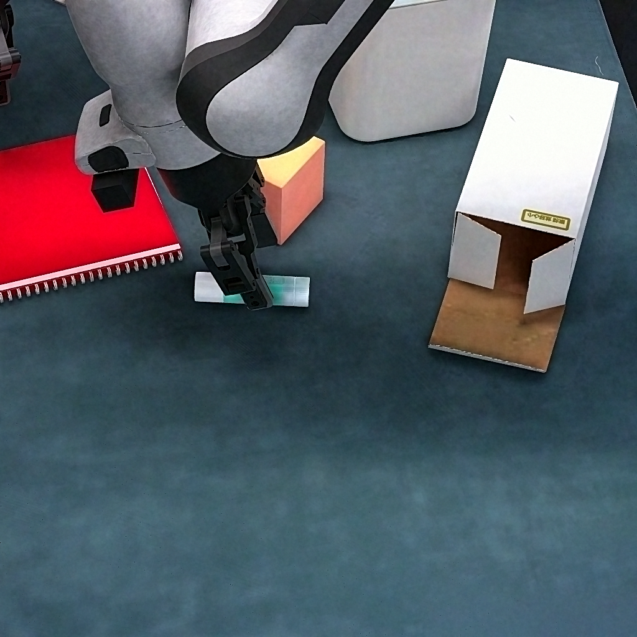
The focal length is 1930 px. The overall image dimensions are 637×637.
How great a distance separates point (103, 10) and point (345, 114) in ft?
1.41

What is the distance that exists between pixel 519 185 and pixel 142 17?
0.40 metres

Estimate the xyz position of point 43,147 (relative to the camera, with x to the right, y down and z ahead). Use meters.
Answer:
(-0.243, -0.152, 1.710)

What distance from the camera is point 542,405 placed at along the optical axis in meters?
1.55

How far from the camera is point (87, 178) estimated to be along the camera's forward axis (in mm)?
1686

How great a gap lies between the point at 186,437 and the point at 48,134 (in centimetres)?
36.7

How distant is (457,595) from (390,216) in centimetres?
39.0

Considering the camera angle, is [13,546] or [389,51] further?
[389,51]

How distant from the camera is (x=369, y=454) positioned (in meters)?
1.51

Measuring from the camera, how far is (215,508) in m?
1.47

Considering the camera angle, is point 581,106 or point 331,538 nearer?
point 331,538

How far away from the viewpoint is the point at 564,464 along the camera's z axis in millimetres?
1509

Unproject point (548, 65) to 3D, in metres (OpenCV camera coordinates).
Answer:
(0.216, -0.239, 1.819)

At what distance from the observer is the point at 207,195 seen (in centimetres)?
146.6

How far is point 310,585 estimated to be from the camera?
1427 millimetres

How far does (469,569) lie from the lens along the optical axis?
144.1 centimetres

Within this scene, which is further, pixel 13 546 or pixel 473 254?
pixel 473 254
